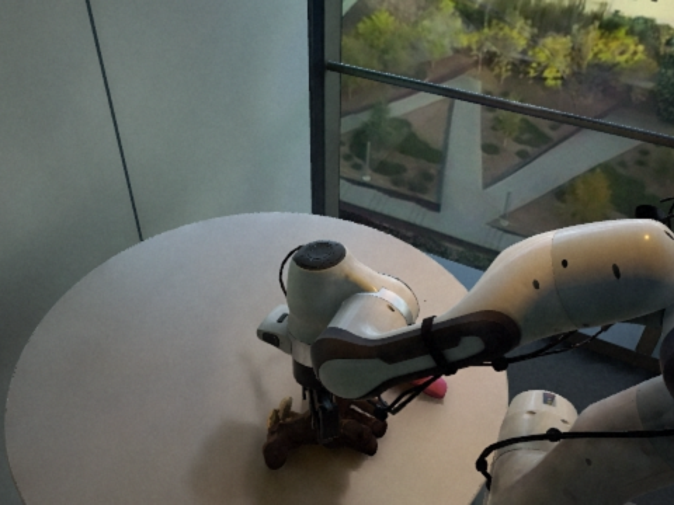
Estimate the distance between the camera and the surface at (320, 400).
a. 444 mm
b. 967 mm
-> b
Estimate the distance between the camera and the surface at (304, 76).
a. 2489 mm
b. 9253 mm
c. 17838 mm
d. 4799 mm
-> a
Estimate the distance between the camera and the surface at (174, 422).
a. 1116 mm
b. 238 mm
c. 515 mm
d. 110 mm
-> a
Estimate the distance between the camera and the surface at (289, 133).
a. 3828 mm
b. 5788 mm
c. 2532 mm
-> c
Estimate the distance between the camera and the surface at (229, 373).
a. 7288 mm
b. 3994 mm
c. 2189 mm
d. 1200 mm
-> d
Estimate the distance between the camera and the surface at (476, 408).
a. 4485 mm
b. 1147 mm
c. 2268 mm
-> b
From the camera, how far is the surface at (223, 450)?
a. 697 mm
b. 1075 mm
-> b
